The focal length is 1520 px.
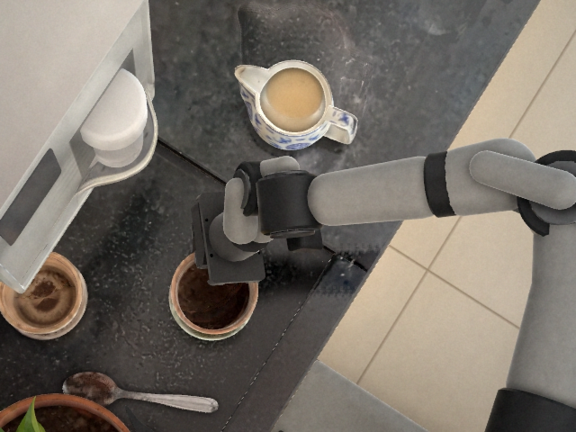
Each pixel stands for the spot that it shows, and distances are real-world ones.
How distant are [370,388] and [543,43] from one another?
740 millimetres

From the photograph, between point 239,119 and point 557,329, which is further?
point 239,119

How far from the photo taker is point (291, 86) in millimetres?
1849

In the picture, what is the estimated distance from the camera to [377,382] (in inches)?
109.78

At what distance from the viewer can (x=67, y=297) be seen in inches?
73.00

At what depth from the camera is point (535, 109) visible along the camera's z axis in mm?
2885

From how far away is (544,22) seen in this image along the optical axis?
114.61 inches

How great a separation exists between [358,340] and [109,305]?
99.6 cm

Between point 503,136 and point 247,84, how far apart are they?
1.138 meters

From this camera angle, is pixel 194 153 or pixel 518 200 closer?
pixel 518 200

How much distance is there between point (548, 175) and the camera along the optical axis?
54.72 inches

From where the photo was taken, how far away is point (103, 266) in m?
1.879

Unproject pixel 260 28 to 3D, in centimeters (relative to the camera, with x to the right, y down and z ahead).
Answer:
(-3.5, -23.7, 191.7)

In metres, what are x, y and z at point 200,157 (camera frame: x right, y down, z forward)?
(-0.109, -0.072, 1.887)

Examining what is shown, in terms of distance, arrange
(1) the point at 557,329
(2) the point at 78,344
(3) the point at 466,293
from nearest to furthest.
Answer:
(1) the point at 557,329
(2) the point at 78,344
(3) the point at 466,293

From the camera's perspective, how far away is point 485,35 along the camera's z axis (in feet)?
6.352

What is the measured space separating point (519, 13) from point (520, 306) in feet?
3.256

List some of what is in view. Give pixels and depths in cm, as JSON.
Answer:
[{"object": "silver metal spoon", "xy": [101, 391], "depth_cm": 185.5}]
